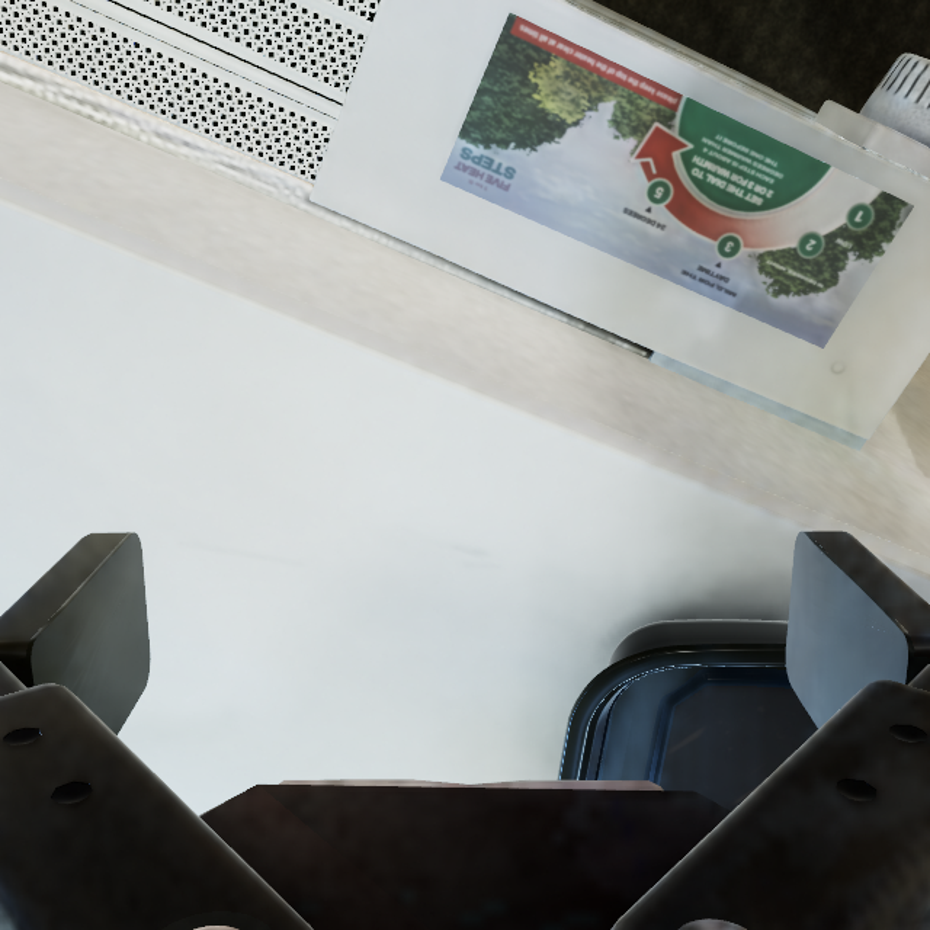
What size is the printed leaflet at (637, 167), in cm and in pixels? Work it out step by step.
Actual size ≈ 20.2 cm
Edges: (474, 95), (871, 272)
Apparent size = √((871 - 474)² + (272 - 95)²) = 435 px
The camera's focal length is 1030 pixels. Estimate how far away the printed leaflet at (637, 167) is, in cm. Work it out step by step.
Distance = focal length × actual size / apparent size = 1030 × 20.2 / 435 = 47.8 cm
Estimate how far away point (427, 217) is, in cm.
47.7
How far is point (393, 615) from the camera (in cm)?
37.3
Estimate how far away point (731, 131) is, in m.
0.457
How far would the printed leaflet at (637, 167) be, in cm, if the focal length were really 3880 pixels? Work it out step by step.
Distance = focal length × actual size / apparent size = 3880 × 20.2 / 435 = 180.2 cm
